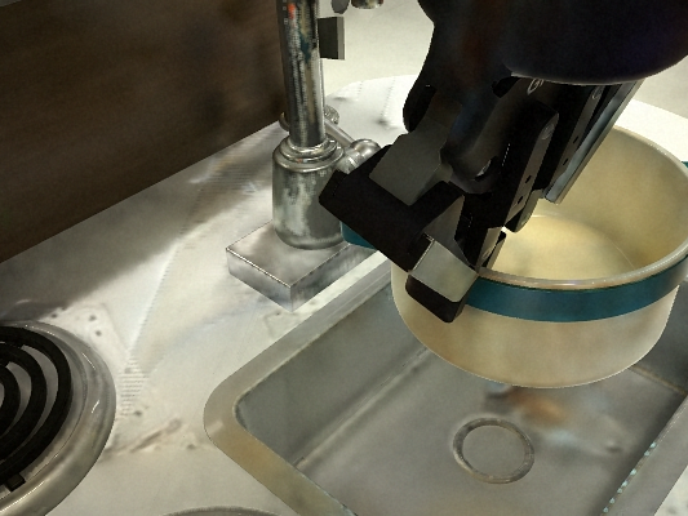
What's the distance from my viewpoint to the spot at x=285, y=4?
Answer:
0.350 m
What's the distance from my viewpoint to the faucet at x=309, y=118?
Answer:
0.384 m
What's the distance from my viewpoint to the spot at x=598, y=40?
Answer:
0.155 m
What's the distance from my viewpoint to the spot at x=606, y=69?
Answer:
0.161 m
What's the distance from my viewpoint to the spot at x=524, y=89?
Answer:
0.183 m
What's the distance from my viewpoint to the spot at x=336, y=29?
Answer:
0.493 m
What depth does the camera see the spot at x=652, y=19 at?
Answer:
0.152 m
